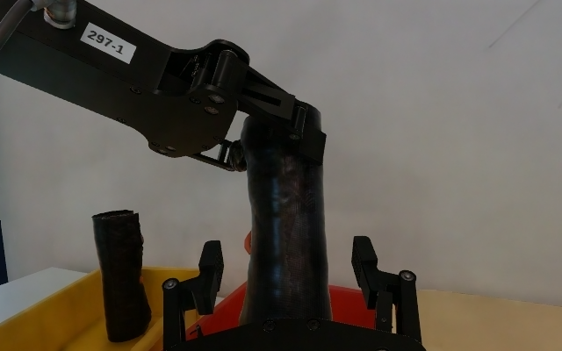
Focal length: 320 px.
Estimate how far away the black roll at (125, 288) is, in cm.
41.1
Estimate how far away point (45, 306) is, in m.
0.381
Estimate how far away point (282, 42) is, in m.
0.446
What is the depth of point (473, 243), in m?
0.381
